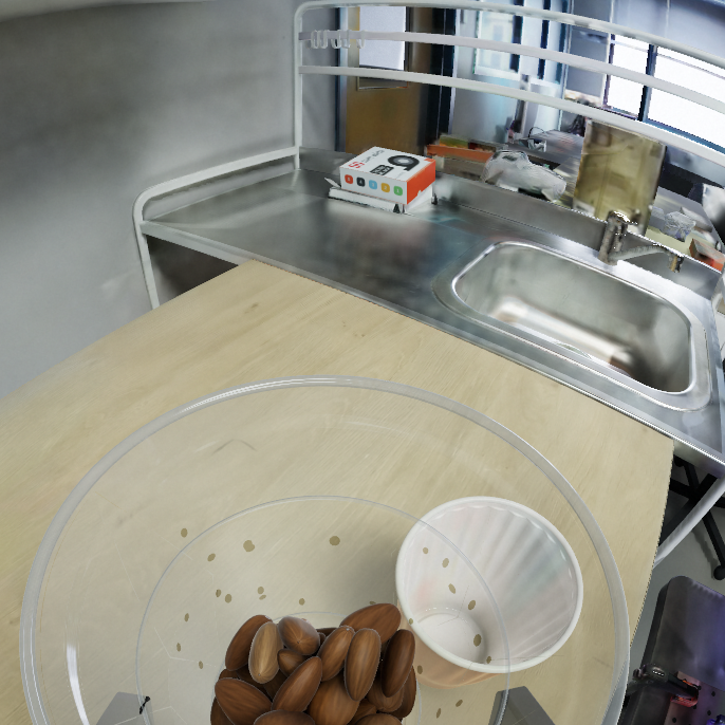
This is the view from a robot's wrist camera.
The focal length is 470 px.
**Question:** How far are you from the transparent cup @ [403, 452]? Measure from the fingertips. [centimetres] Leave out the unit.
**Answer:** 6.5

